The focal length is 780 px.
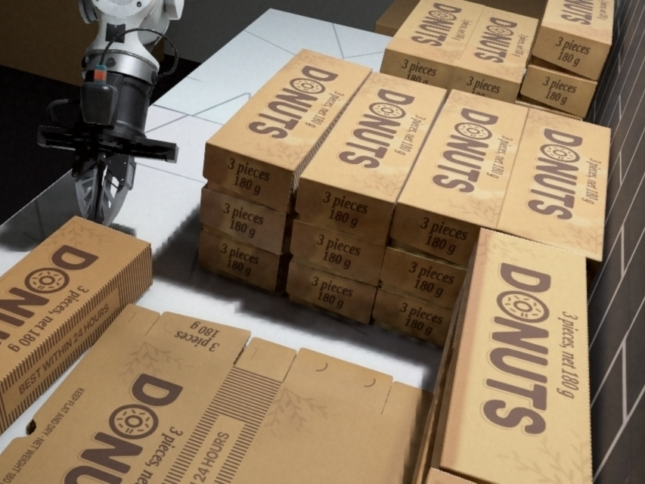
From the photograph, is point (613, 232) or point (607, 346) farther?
point (613, 232)

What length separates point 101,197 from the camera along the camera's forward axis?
0.812 meters

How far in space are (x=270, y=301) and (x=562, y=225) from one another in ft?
1.003

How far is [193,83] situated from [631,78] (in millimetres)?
659

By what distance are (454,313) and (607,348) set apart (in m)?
0.160

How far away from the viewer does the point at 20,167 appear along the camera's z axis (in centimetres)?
236.2

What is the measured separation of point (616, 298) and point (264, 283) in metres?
0.371

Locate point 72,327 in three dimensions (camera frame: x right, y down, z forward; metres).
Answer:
(-0.225, 0.077, 0.696)

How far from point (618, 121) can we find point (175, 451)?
596mm

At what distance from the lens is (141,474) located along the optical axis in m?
0.614

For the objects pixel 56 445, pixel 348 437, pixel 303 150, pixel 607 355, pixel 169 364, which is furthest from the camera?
pixel 303 150

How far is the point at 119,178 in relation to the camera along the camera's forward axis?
808 mm

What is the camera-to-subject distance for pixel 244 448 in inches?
25.50

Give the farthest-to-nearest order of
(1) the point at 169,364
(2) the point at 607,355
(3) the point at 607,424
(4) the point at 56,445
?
(1) the point at 169,364 → (4) the point at 56,445 → (2) the point at 607,355 → (3) the point at 607,424

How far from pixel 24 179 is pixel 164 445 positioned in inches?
73.67

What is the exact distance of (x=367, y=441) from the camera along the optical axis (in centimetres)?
67.0

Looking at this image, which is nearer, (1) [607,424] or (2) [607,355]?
(1) [607,424]

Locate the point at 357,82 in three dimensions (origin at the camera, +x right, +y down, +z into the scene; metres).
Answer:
(0.041, -0.189, 0.922)

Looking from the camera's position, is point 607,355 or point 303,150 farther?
point 303,150

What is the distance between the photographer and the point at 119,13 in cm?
79.9

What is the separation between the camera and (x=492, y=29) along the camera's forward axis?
1.145 m

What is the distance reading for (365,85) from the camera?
918mm

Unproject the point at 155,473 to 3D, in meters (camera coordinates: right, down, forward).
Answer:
(-0.133, 0.184, 0.616)
